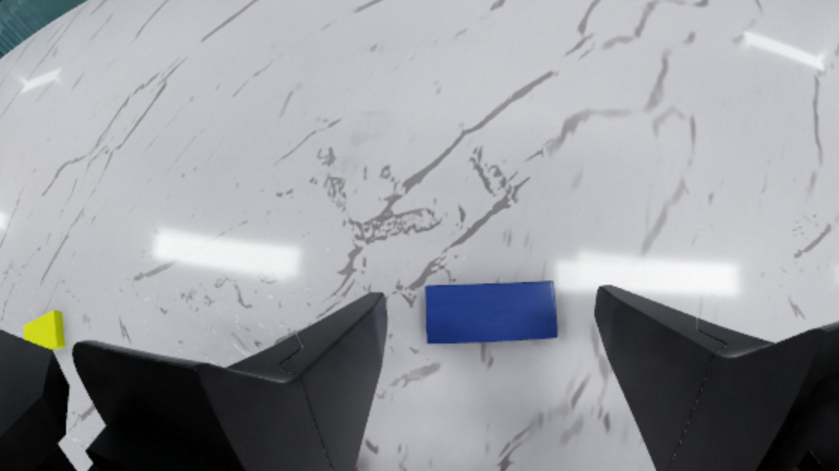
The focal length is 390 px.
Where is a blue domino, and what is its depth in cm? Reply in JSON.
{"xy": [445, 308], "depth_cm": 12.7}
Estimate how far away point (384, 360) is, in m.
0.13
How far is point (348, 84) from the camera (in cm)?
16.2
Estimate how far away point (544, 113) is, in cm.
15.9
